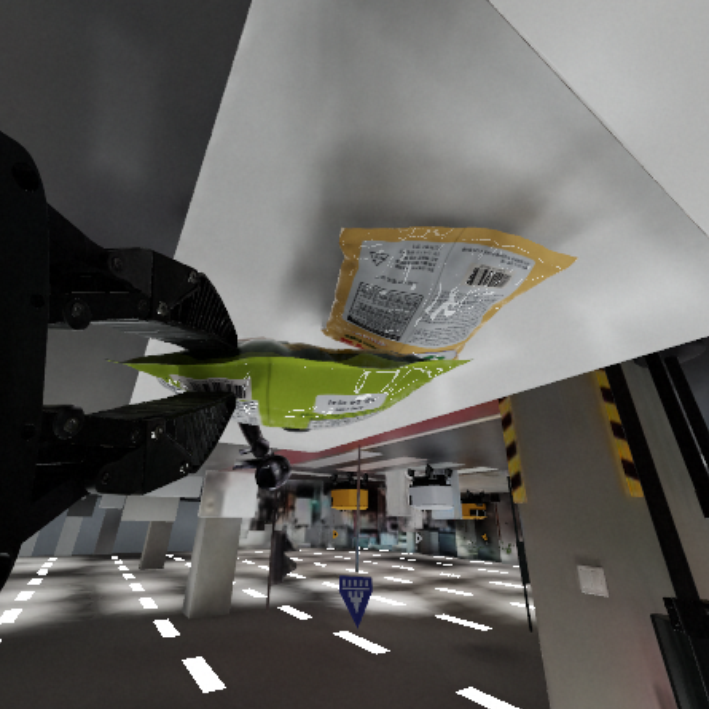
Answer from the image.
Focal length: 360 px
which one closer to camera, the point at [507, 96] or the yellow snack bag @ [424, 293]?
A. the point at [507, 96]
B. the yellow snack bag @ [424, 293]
A. the point at [507, 96]
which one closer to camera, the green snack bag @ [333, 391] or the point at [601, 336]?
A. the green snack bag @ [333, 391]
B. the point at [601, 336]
A. the green snack bag @ [333, 391]
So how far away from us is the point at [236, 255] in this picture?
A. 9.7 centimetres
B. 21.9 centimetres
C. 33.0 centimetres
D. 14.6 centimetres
C. 33.0 centimetres
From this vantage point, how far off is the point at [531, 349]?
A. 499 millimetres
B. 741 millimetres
A. 499 millimetres
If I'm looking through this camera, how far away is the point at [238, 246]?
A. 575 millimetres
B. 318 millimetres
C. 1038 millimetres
B. 318 millimetres
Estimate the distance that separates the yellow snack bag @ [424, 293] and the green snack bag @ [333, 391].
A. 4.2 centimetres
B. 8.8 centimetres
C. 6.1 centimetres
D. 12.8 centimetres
D. 12.8 centimetres
